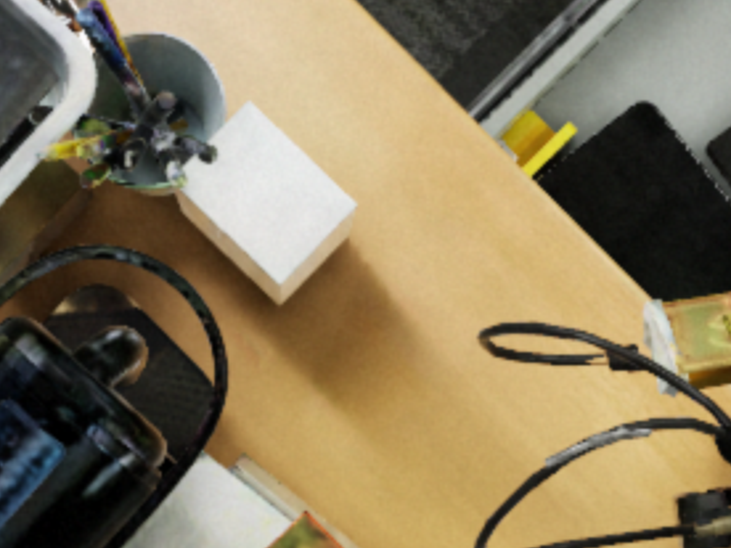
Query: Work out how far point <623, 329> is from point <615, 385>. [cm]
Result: 3.0
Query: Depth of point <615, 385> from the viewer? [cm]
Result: 113.5
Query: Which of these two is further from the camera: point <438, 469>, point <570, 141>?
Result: point <570, 141>
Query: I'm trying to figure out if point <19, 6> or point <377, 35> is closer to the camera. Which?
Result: point <19, 6>
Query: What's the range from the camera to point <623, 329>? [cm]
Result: 113.8
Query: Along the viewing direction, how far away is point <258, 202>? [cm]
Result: 101.1
